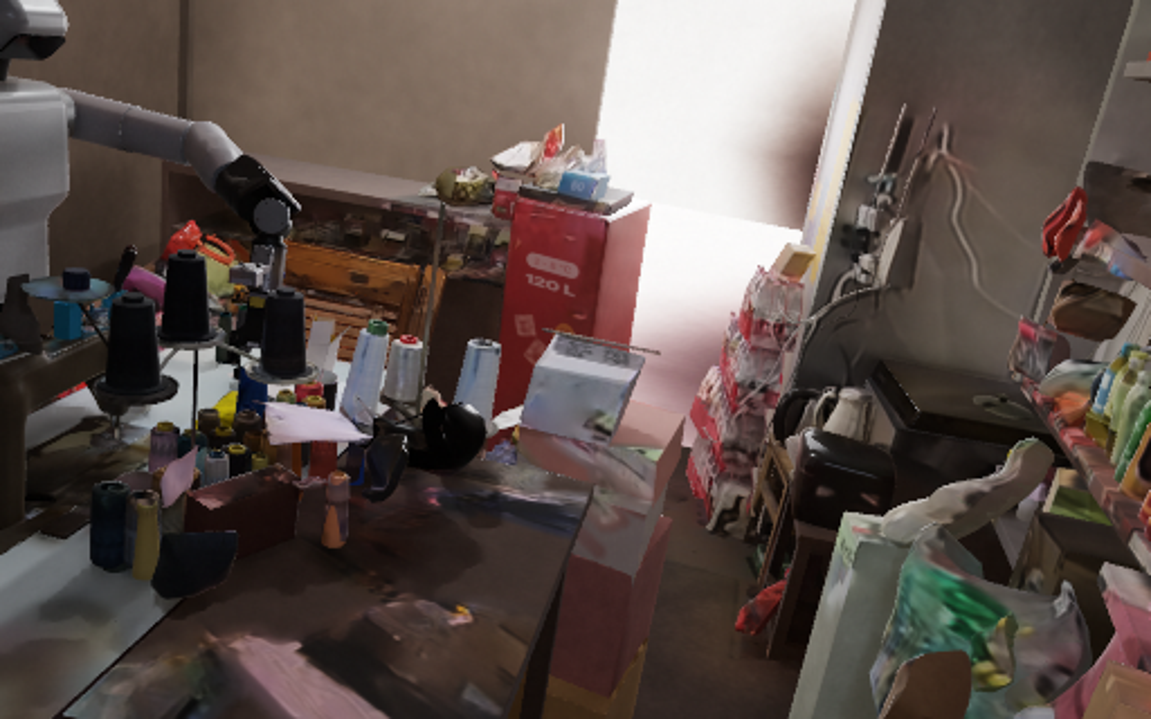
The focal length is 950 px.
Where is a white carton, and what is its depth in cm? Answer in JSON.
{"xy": [572, 405], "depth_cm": 182.0}
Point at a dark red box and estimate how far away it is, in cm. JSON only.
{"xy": [268, 495], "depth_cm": 132.8}
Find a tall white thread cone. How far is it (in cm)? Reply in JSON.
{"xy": [488, 353], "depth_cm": 163.2}
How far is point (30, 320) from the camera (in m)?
1.267
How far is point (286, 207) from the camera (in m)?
1.572
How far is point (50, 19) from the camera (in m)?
1.586
